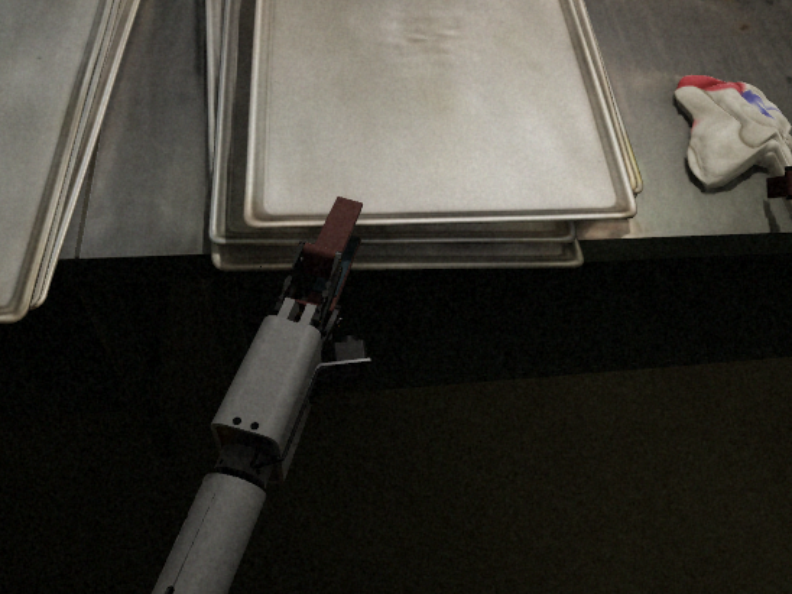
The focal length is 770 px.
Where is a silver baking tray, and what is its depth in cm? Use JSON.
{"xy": [448, 57], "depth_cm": 75.6}
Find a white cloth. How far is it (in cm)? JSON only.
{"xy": [726, 110], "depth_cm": 84.0}
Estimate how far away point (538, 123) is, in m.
0.724
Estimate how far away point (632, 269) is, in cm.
151.4
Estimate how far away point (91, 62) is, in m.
0.717
